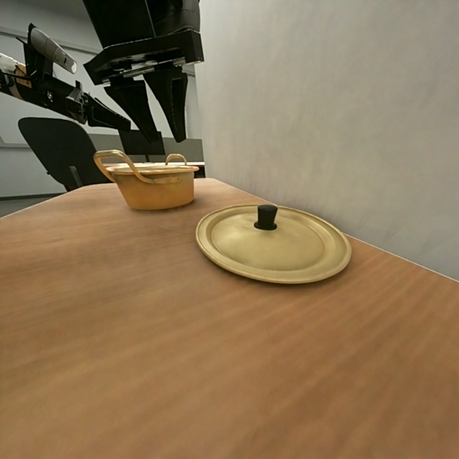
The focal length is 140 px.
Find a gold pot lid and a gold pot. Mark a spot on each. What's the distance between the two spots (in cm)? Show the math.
Gold pot lid: pixel (235, 246), depth: about 13.9 cm
Gold pot: pixel (136, 184), depth: about 21.5 cm
Gap across the image: about 17.5 cm
Depth gap = 21.5 - 13.9 = 7.6 cm
Total distance = sqrt(gap across the image^2 + depth gap^2) = sqrt(17.5^2 + 7.6^2) = 19.1 cm
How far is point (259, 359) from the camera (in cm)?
6.6
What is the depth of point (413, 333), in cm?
7.6
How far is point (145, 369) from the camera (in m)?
0.06
